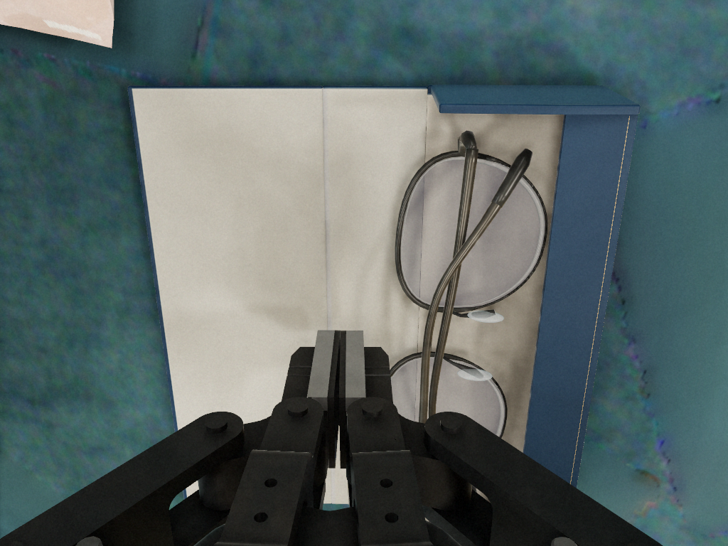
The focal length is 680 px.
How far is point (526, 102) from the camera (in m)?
0.168
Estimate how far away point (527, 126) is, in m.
0.195
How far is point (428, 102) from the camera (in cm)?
19.3
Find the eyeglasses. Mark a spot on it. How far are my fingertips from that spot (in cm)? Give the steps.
Where the fingertips would meet: pixel (340, 369), depth ≈ 19.9 cm
Eyeglasses: pixel (477, 259), depth ≈ 21.1 cm
Ahead = object depth - fingertip depth = 21.1 - 19.9 = 1.2 cm
Right of the fingertips ≈ 4.2 cm
Down from the fingertips ≈ -3.2 cm
Straight-line distance = √(ahead² + right² + down²) = √(1.2² + 4.2² + (-3.2)²) = 5.4 cm
